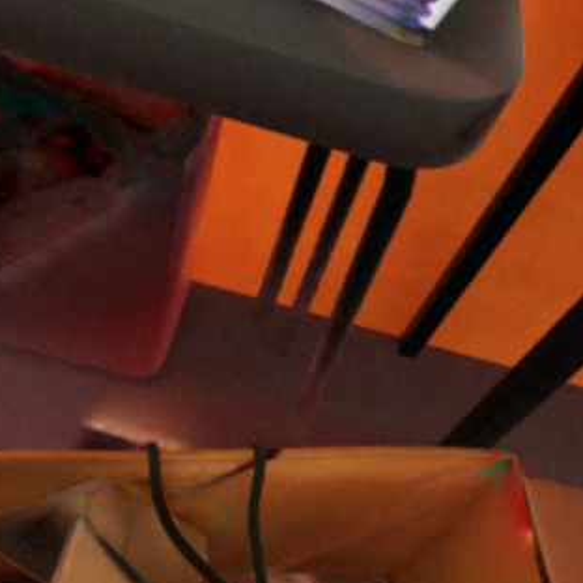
In camera coordinates, pixel (182, 466) has a depth of 11.3 inches.
In camera coordinates, pixel (36, 352) has a depth of 35.9 inches.
In camera coordinates, pixel (116, 187) has a depth of 24.6 inches.
In camera coordinates, pixel (440, 565) has a depth of 15.1 inches.
